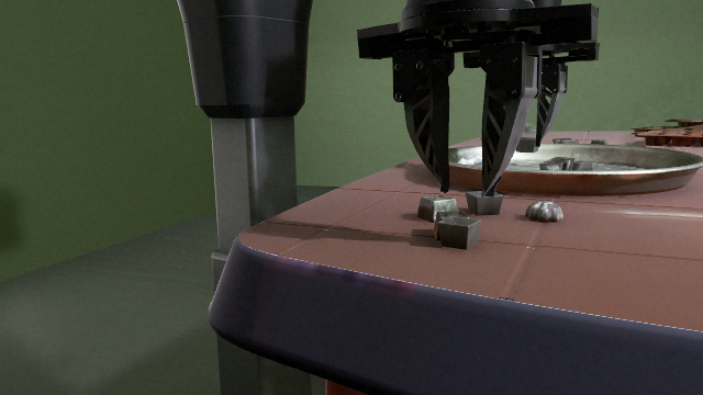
Need to know how much deeper pixel (x=698, y=234) is than pixel (x=307, y=329). (in millimeters) Digits only. -> 55
camera to pixel (x=684, y=373) distance pls
(in millimeters) Digits only. -> 221
What is the Euclidean distance between pixel (x=601, y=280) and the molded sweet at (x=455, y=236)? (in millimeters) Digits only. -> 91
how far away is the molded sweet at (x=455, y=236) from the camera in this shot
(in millimeters) Digits only. -> 348
For this image, is the brown heart cavity mold at (x=659, y=136) less than 400 millimeters away from the camera? Return a boolean. -> False
